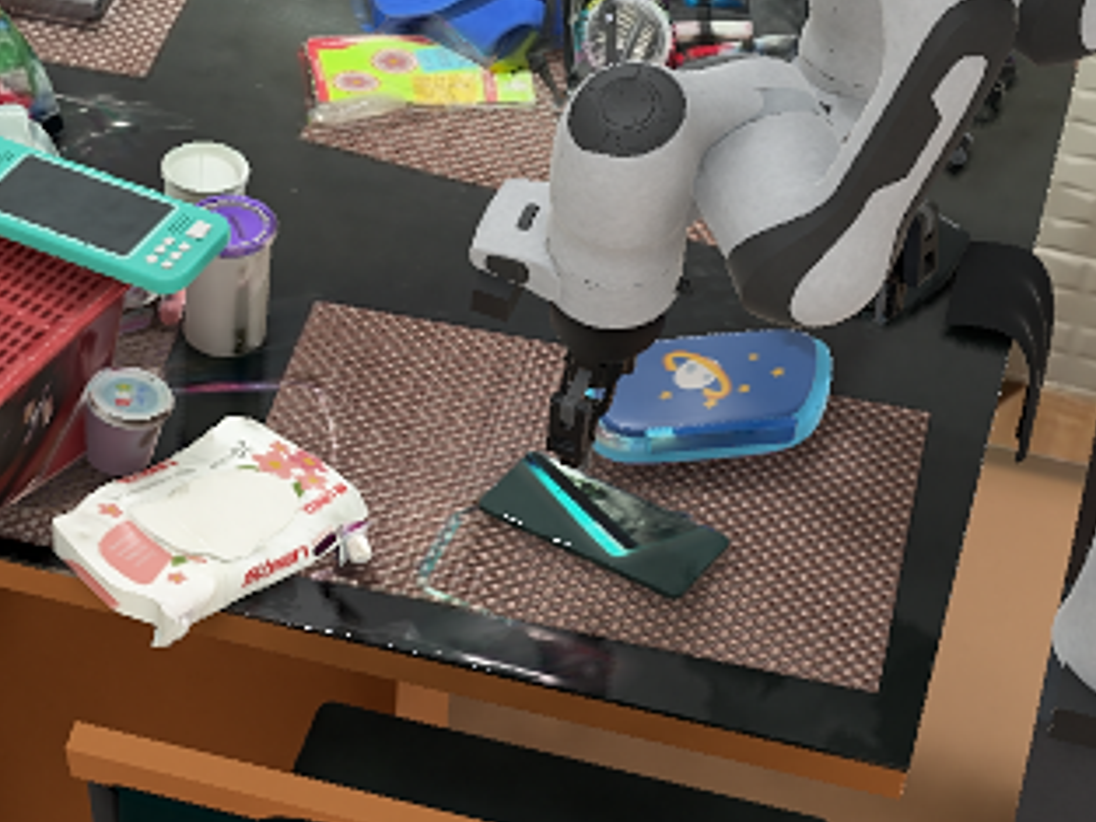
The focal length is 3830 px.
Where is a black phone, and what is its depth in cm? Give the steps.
Location: (625, 543)
Edges: (501, 476), (706, 571)
Size in the image = √((706 - 501)² + (571 - 476)²) = 226 px
True size ≈ 16.1 cm
Depth = focal length · true size / size in the image = 3830 · 16.1 / 226 = 272.8 cm
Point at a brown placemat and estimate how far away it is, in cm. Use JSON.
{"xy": [828, 568], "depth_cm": 260.2}
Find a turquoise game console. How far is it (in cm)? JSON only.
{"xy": [120, 211], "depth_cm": 267.9}
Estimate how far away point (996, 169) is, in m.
2.974
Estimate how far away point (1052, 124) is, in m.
3.022
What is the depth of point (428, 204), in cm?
294.6
